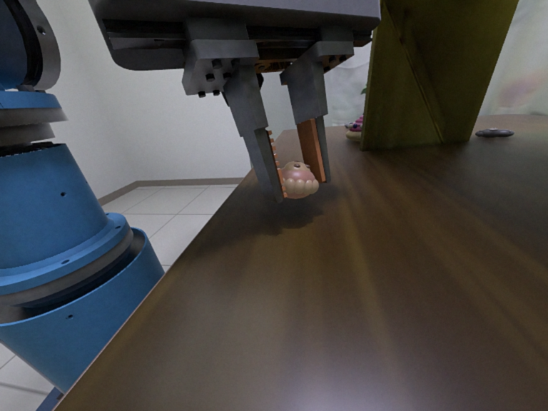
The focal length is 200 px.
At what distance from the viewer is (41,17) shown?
7.24 inches

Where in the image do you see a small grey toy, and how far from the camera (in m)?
(506, 133), 0.259 m

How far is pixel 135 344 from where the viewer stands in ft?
0.229

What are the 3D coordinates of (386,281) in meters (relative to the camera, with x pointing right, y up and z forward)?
(0.047, -0.032, 0.083)

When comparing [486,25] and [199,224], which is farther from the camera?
[199,224]

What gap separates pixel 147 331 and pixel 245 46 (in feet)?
0.381

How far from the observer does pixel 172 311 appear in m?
0.080

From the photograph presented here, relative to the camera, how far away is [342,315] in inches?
2.85

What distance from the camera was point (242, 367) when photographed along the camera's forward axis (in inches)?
2.39

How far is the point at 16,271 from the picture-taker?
0.614 ft

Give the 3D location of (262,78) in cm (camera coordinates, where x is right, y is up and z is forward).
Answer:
(-0.8, 8.4, 13.1)

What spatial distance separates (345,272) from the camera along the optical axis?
9.0 centimetres

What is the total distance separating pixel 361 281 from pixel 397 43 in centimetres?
26.6

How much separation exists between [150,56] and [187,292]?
0.345 ft

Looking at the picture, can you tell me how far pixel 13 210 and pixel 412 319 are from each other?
0.296m

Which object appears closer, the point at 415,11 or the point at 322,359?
the point at 322,359

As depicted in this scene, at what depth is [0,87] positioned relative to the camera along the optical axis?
0.528ft

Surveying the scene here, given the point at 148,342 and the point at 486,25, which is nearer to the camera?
the point at 148,342
